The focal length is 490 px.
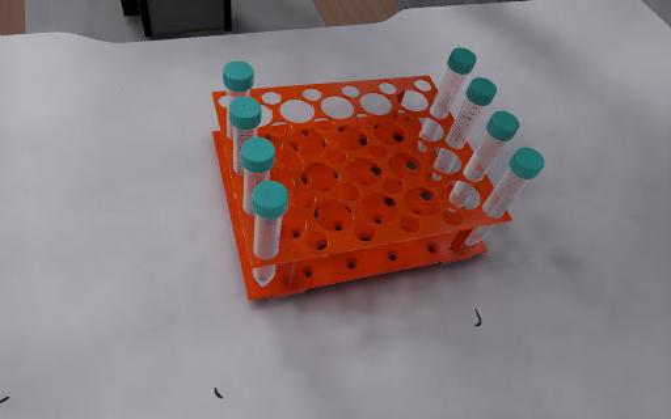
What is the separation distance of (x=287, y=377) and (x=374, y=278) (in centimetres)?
10.6

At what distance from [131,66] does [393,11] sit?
66.42 inches

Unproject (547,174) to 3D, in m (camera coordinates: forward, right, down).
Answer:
(0.506, 0.217, -0.036)

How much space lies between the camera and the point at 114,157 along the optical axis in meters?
0.43

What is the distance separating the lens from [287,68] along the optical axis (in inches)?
21.09

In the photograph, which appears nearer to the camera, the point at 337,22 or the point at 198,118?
the point at 198,118

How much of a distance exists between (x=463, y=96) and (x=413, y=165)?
0.13m

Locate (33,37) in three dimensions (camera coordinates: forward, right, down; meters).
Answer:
(0.500, -0.306, -0.174)

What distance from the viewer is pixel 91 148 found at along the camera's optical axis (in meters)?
0.43

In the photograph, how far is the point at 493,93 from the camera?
37.5cm

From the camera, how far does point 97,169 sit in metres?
0.42

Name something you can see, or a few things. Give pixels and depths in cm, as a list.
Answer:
- green capped test tube (451, 84): 41.2 cm
- orange test tube rack (431, 212): 44.0 cm

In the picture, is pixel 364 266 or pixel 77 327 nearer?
pixel 77 327

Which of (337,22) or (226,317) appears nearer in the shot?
(226,317)

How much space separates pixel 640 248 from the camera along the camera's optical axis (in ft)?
1.54

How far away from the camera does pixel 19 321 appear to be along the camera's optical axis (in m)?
0.34

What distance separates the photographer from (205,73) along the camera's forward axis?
1.673 ft

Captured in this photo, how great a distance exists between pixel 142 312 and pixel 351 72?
1.105 feet
